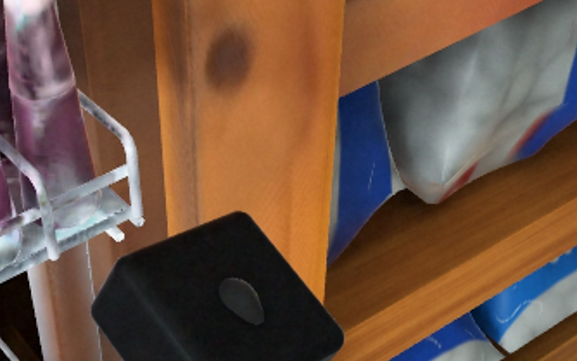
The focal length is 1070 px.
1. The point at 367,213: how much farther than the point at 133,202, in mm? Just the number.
277
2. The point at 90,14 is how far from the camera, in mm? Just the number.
355
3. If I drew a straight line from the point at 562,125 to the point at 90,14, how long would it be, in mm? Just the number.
402
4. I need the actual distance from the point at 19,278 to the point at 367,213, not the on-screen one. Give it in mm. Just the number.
359
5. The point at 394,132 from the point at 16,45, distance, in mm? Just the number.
362
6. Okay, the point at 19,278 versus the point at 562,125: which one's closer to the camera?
point at 562,125
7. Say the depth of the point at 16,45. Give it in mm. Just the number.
276
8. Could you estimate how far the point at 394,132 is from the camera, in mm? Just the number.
614
